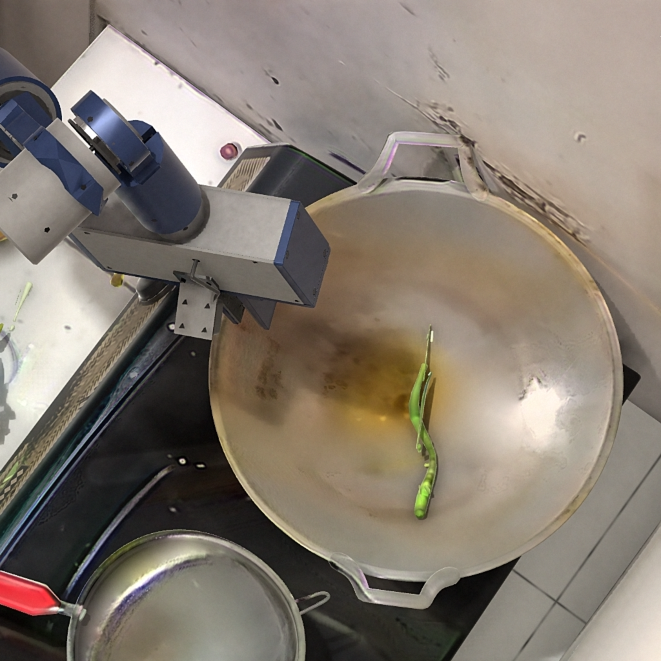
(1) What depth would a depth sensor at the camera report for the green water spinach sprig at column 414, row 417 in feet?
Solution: 6.0
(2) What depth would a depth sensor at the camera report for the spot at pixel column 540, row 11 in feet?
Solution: 5.2
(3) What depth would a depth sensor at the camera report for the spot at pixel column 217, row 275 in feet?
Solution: 5.2
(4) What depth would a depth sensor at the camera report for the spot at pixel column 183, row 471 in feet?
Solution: 6.0
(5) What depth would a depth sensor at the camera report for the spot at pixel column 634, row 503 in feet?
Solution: 6.5
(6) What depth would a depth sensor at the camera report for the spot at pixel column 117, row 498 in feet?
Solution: 6.0
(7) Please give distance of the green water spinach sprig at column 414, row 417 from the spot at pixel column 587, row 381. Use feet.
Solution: 0.4
